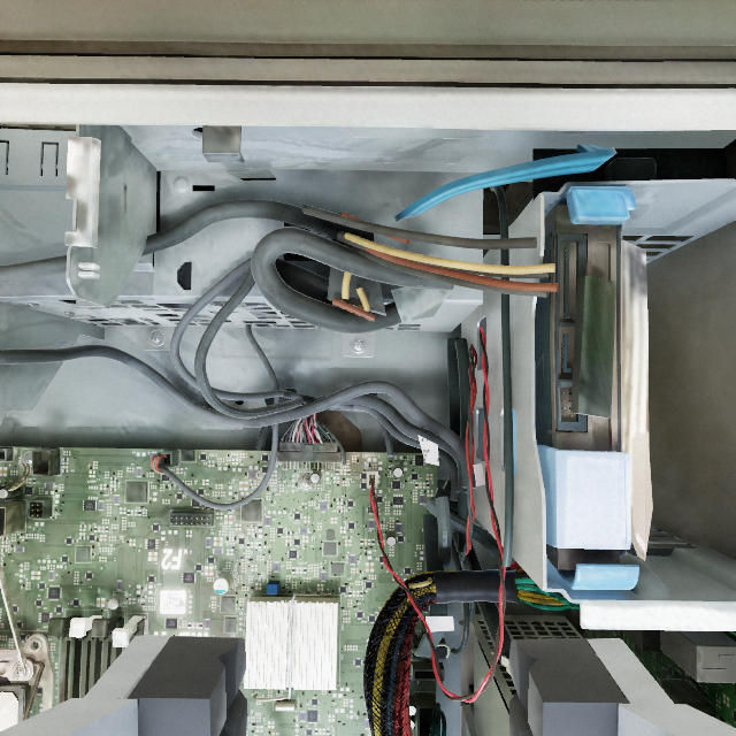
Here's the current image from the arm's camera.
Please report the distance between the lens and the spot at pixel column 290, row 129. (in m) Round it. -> ~0.19 m
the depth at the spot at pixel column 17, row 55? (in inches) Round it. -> ~6 in
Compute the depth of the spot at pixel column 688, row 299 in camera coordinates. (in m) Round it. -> ~0.22 m
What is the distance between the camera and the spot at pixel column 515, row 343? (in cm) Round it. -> ~19 cm
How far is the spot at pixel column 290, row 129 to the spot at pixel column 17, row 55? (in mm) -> ~75 mm
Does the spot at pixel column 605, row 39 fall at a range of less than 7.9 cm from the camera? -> No
